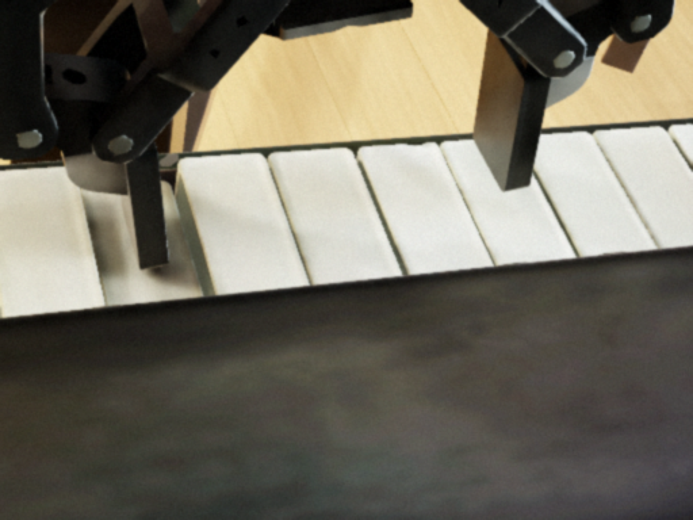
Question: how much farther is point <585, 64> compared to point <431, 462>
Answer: 0.170 metres

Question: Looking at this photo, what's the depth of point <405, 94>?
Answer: 1.616 metres

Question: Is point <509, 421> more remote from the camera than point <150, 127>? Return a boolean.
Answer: false

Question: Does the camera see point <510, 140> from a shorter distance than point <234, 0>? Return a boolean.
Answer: false

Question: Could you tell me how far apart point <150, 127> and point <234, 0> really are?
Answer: 0.037 metres

